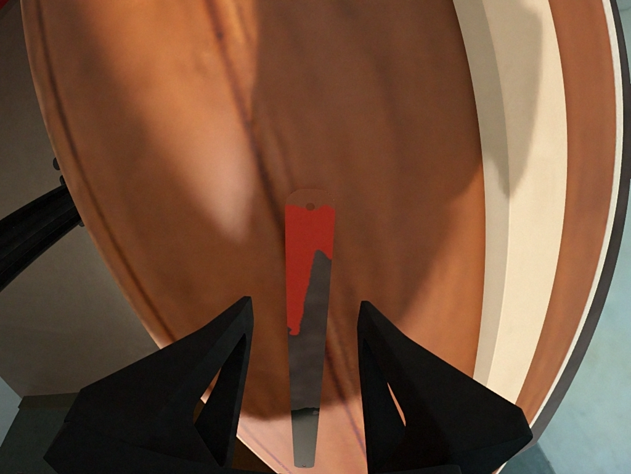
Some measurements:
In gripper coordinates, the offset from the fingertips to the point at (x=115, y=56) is 8.4 centimetres to the left, 10.5 centimetres up and 3.1 centimetres forward.
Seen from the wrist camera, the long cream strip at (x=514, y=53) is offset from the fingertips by 7.4 centimetres to the right.
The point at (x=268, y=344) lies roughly 6.5 centimetres from the fingertips.
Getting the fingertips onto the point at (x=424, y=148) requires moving 4.9 centimetres to the right, 5.8 centimetres up and 3.2 centimetres forward.
